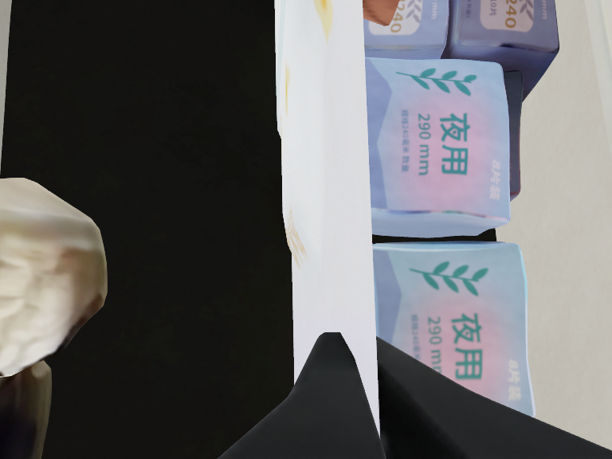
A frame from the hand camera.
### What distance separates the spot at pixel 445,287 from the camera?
424 mm.

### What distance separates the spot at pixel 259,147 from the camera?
853 mm.

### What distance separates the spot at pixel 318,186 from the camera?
125 mm.

